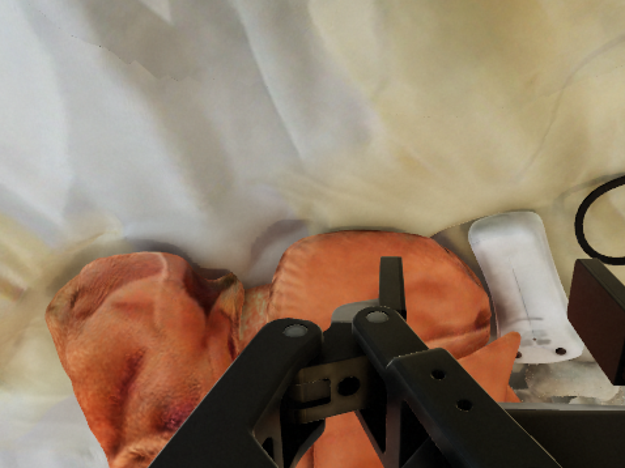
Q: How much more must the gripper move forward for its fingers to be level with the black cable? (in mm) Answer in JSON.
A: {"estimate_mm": 138}
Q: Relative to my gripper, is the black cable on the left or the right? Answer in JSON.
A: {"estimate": "right"}
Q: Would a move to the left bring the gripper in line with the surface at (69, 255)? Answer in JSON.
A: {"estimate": true}
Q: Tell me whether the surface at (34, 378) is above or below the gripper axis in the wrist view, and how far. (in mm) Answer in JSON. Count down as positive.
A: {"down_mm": 179}
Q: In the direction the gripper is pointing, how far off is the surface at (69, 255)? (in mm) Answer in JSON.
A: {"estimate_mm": 152}
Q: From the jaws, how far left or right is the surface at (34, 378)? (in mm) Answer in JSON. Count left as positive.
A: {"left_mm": 314}
